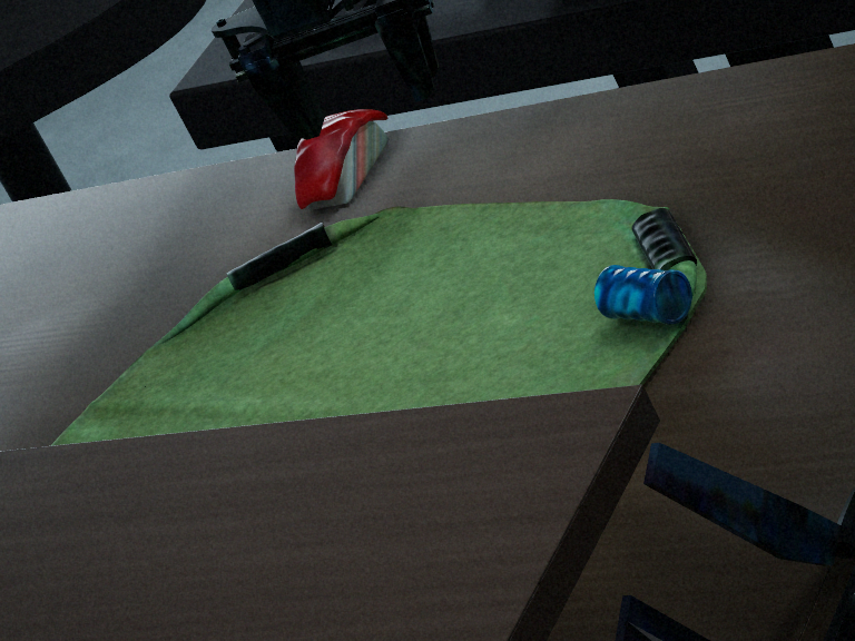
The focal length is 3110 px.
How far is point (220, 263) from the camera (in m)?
1.498
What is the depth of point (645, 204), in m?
1.364
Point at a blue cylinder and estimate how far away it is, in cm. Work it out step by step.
Location: (670, 299)
Opposite edges: (594, 290), (692, 299)
Span in the image = sqrt((692 - 594)**2 + (299 - 290)**2) = 98 px
True span ~ 4.1 cm
Depth = focal length * true span / span in the image = 3110 * 4.1 / 98 = 130.1 cm
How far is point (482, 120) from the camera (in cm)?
150.5
